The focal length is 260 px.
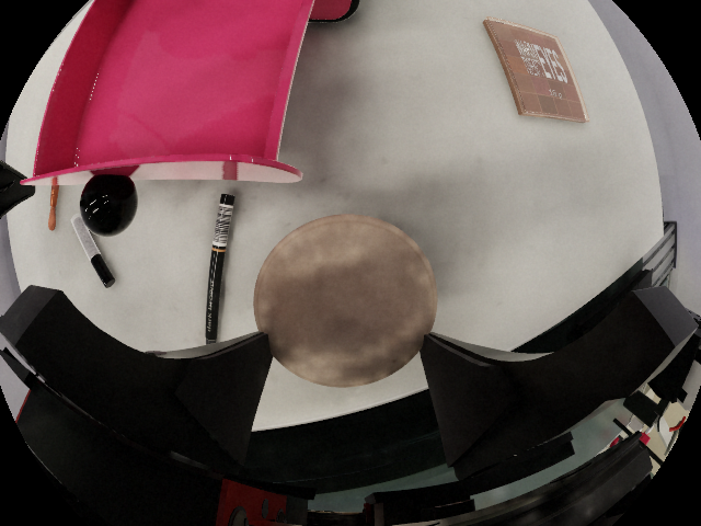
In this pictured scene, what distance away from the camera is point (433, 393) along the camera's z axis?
107 mm

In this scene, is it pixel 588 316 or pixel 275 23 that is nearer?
pixel 275 23

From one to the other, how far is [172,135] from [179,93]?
0.02 m

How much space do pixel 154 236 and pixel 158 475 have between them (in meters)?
0.23

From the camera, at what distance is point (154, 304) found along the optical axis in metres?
0.18

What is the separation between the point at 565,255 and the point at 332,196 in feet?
0.74

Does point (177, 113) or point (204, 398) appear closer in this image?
point (204, 398)

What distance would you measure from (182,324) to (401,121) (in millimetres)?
243

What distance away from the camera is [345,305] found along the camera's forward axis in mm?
119

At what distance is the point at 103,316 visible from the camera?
18.3 cm

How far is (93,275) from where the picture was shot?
17.4cm

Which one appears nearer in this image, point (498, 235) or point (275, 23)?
point (275, 23)

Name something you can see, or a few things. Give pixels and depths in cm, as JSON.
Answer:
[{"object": "long dark makeup pencil", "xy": [210, 330], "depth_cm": 17.7}, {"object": "brown pink eyeshadow palette", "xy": [549, 73], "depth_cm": 14.2}, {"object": "beige round powder puff", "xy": [368, 308], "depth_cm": 12.0}]

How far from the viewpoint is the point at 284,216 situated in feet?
0.57

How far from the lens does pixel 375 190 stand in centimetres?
17.2

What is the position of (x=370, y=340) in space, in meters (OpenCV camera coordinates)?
(0.010, 0.038, 0.123)

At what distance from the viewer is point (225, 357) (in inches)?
3.07

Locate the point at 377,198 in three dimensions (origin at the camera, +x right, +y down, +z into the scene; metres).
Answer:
(0.019, -0.045, 0.174)
